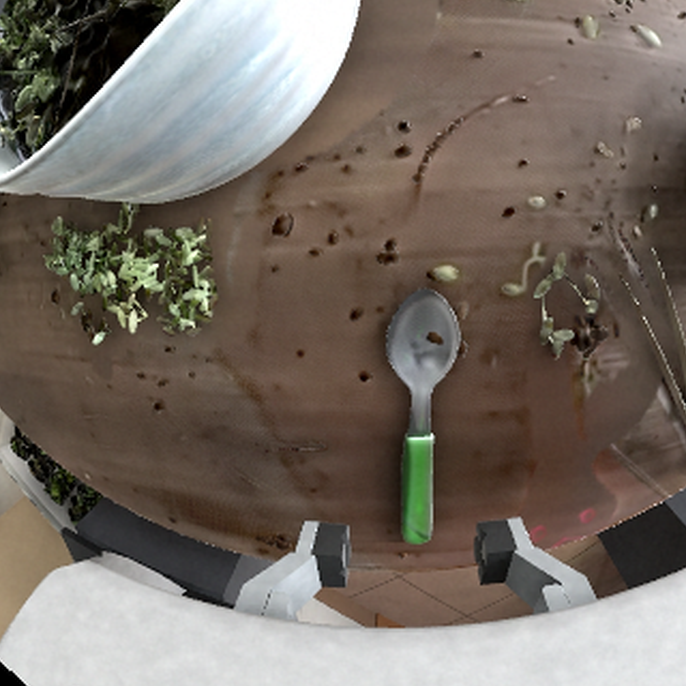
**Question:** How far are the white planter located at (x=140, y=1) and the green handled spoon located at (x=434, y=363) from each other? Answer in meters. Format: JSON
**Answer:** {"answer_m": 0.173}

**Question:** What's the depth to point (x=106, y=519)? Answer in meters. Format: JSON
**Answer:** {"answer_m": 0.279}

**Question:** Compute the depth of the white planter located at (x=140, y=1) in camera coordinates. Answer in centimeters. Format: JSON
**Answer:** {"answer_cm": 7.4}

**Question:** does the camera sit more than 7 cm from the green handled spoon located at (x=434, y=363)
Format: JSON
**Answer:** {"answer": true}

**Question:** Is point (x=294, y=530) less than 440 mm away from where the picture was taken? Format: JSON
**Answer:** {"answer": true}

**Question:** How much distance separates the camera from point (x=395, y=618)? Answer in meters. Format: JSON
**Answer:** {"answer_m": 1.344}

